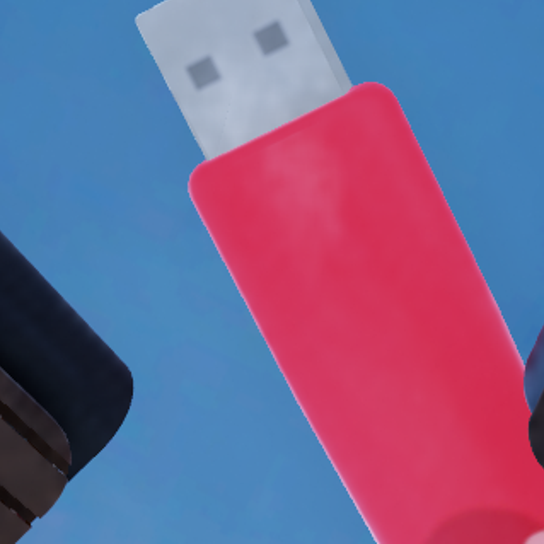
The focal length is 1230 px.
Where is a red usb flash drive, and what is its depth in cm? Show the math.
Location: (457, 413)
Edges: (261, 331), (460, 232)
Size in the image = √((460 − 261)² + (331 − 232)²) = 222 px
Real size ≈ 1.7 cm
Distance = focal length × real size / size in the image = 1230 × 1.7 / 222 = 9.4 cm
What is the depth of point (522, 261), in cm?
9.8
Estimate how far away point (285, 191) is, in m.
0.09
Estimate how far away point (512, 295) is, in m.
0.10
